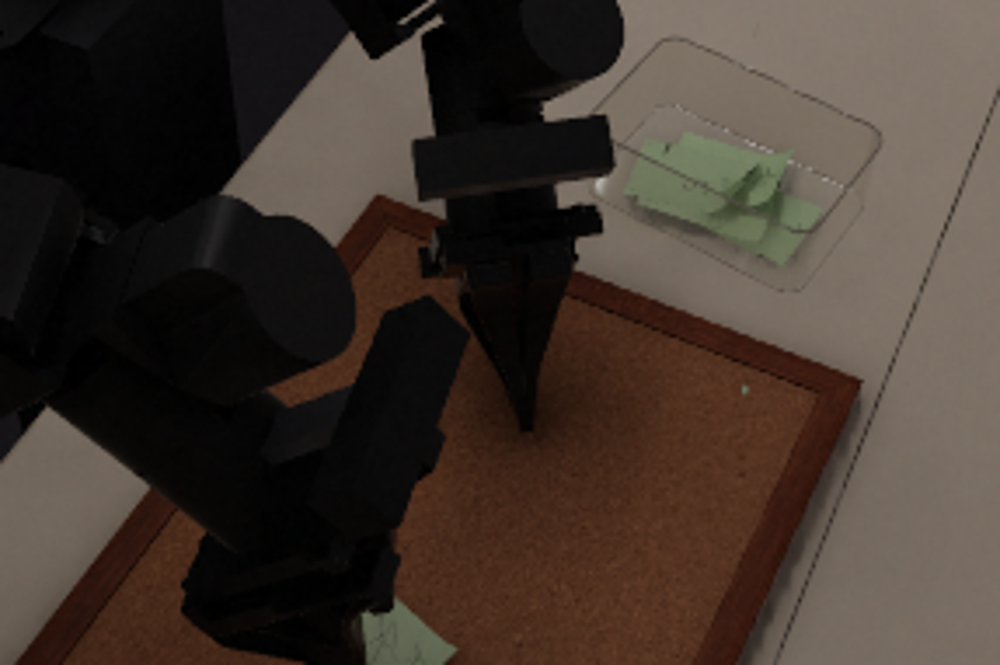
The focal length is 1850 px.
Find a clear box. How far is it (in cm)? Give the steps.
Pixel: (775, 116)
Opposite edges: (605, 97), (853, 221)
Apparent span = sqrt((853 - 605)^2 + (221 - 97)^2) = 277 px
Actual span ≈ 16.2 cm
Depth = focal length * actual span / apparent span = 1850 * 16.2 / 277 = 108.2 cm
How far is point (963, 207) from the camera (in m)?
1.115
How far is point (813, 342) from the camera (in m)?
1.033
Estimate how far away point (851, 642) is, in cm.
90.0
